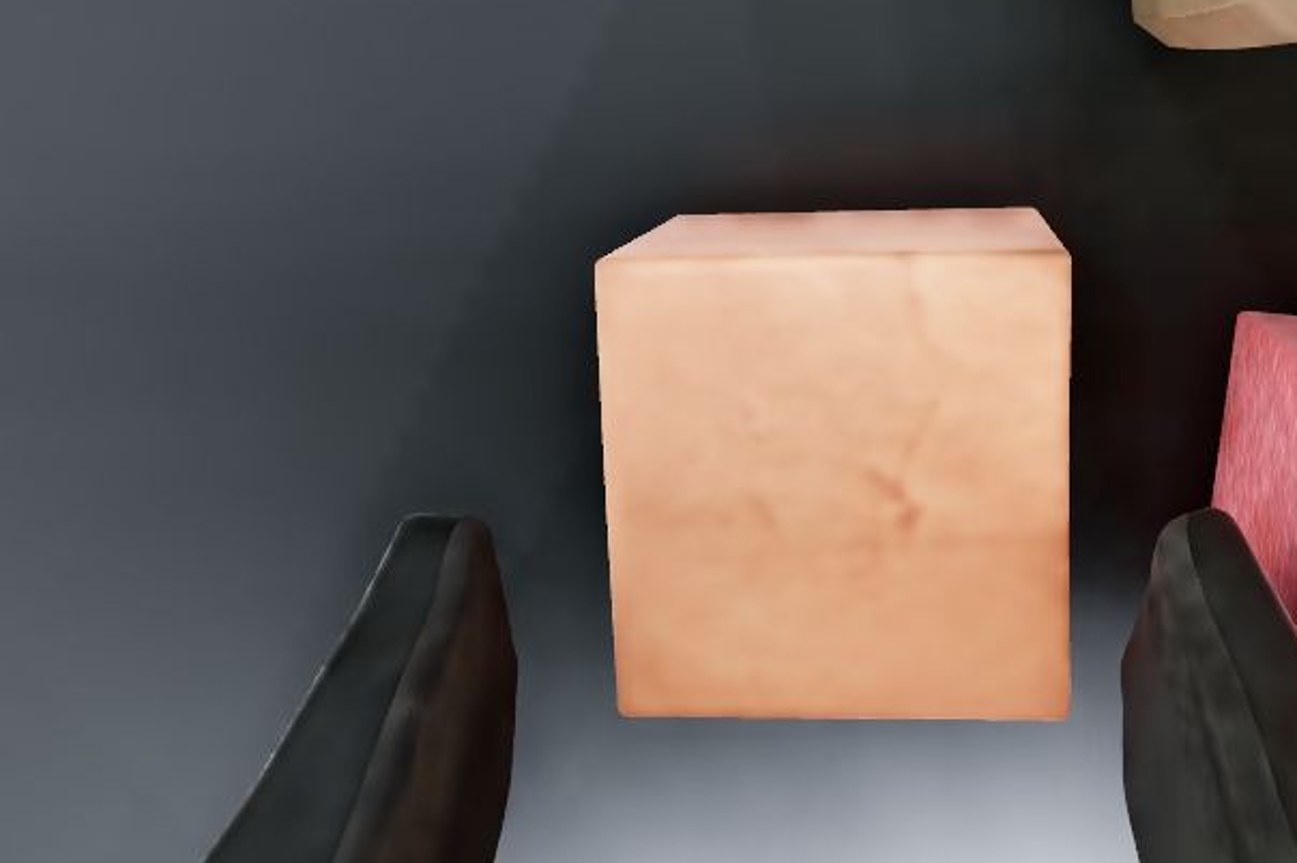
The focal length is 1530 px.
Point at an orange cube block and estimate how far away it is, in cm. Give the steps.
Position in the image: (819, 432)
Endpoints: (833, 212), (833, 718)
Size in pixels = 718 - 212 = 506 px
Real size ~ 4.0 cm
Depth = focal length * real size / size in pixels = 1530 * 4.0 / 506 = 12.1 cm
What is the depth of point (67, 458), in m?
0.152
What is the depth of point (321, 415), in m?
0.149
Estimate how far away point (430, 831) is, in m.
0.102
